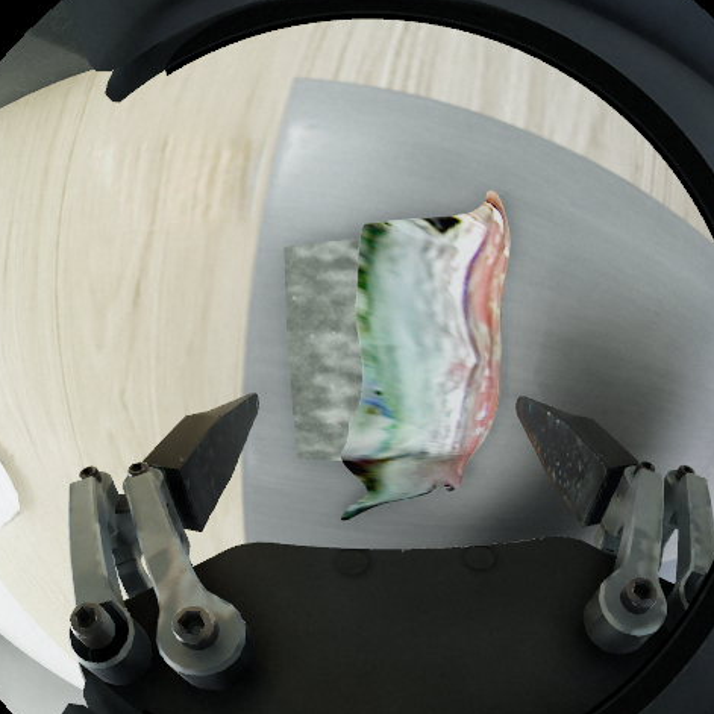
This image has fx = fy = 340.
Along the viewing direction, how far away is the surface at (294, 710)?
~2.1cm.
Along the viewing direction, how far away is the surface at (616, 457)?
~6.7cm.
Along the viewing direction, how far away is the surface at (567, 447)?
~8.3cm.
Along the viewing direction, how far away is the surface at (490, 396)?
~15.2cm.
Along the viewing direction, how far away is the surface at (306, 358)?
~14.9cm.
Along the viewing direction, how far away is the surface at (441, 231)?
~12.8cm.
